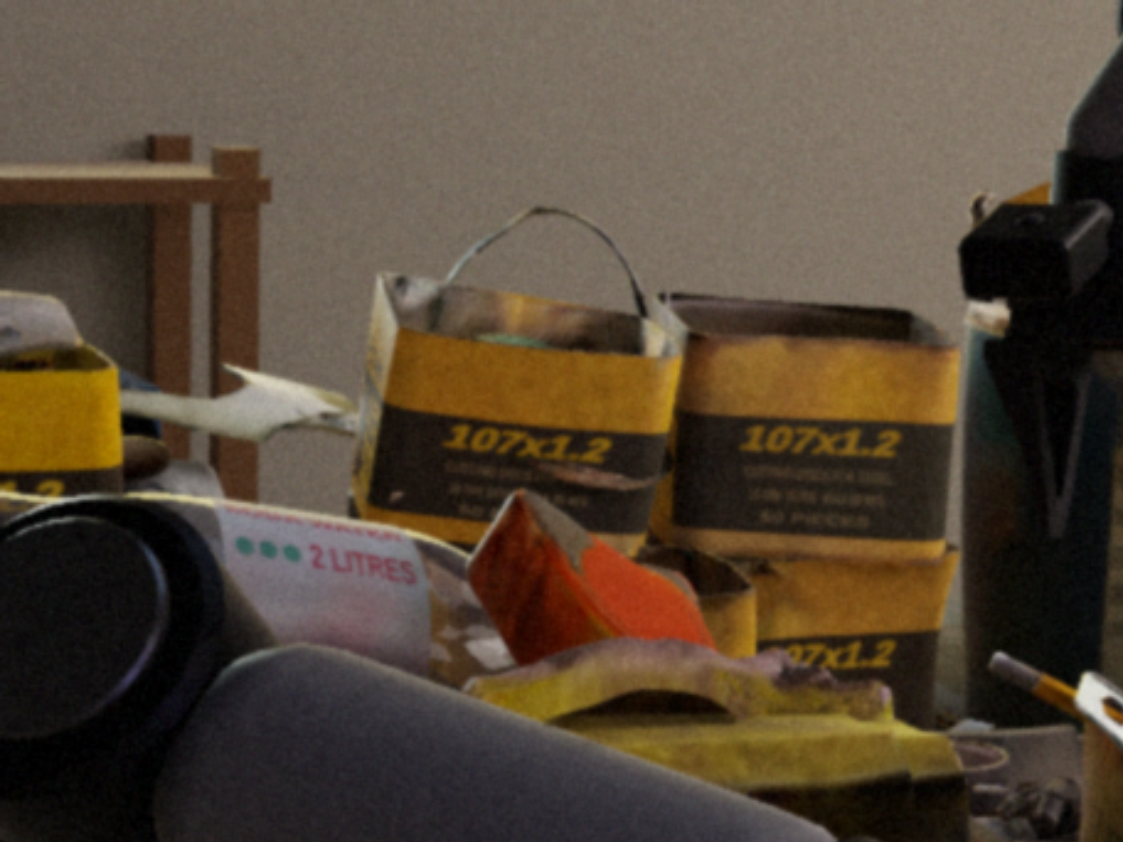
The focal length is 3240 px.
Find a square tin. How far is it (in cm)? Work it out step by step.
Pixel: (456, 377)
Edge pixels: (365, 364), (676, 388)
Apparent span = sqrt((676 - 365)^2 + (388 - 364)^2) = 312 px
True span ≈ 14.4 cm
Distance = focal length * true span / apparent span = 3240 * 14.4 / 312 = 149.5 cm
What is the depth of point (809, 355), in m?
1.46
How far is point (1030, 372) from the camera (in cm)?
121.7
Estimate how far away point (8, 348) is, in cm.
127.0
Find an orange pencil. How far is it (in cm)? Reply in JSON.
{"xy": [1006, 670], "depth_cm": 110.9}
